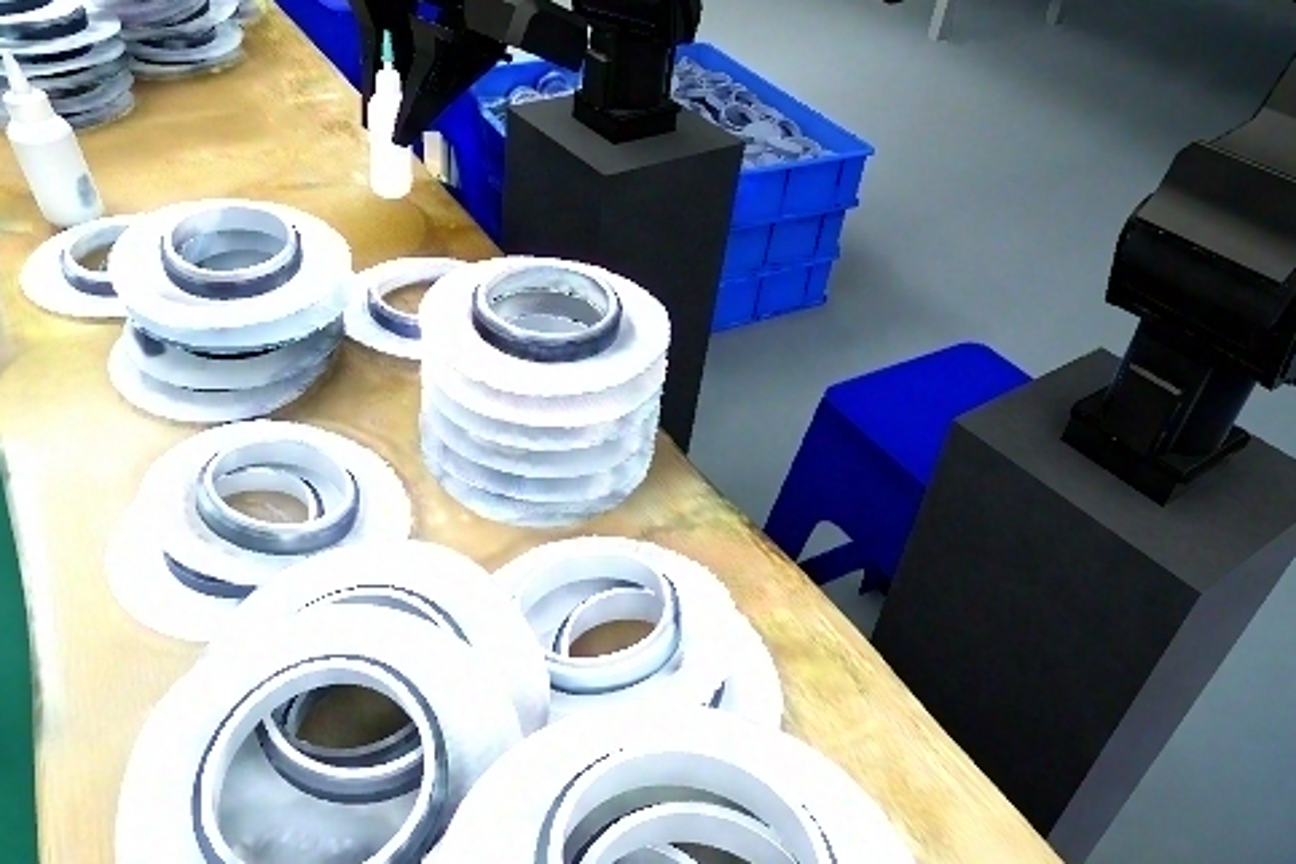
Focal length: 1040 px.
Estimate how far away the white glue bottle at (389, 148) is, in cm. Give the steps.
Real size ≈ 5.9 cm
Edge pixels: (387, 96), (391, 197)
Size in the image = √((391 - 387)² + (197 - 96)²) = 101 px
Distance from the camera = focal length × real size / size in the image = 1040 × 5.9 / 101 = 60.8 cm
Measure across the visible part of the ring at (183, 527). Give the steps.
Real size ≈ 10.8 cm
Edge pixels: (150, 535), (380, 460)
Size in the image = √((380 - 150)² + (535 - 460)²) = 242 px
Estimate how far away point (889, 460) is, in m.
0.887
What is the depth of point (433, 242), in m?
0.661
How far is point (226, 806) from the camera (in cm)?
29.6
